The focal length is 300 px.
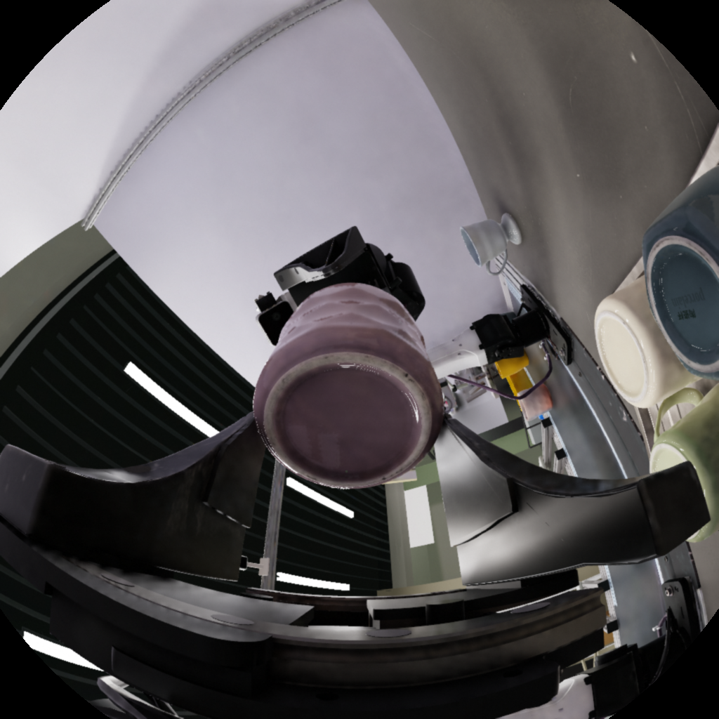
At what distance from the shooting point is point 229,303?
83.7 centimetres

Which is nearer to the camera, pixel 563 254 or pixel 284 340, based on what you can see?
pixel 284 340

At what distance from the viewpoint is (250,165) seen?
1.887 ft

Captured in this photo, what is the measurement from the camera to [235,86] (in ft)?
1.42

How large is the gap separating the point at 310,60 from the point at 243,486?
75.7cm

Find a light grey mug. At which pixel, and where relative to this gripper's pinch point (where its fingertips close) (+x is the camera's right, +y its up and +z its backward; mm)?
[489, 232], offset (236, 247, -333)

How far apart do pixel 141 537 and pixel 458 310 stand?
3.060 ft

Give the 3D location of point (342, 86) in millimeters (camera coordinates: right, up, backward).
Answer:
(-37, 589, -462)

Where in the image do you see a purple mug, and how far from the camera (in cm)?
[383, 392], 11.6 cm

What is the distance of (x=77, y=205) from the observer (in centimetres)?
46.3

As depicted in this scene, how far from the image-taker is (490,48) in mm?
176

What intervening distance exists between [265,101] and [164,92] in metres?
0.23

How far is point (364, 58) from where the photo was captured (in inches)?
16.31

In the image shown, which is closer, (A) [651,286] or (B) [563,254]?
(A) [651,286]

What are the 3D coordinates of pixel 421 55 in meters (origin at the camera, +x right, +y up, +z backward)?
(0.109, 0.531, -0.327)

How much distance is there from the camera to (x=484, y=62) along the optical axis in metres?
0.21

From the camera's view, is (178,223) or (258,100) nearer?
(258,100)

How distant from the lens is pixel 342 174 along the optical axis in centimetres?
60.8

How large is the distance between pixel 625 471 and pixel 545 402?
0.41 meters
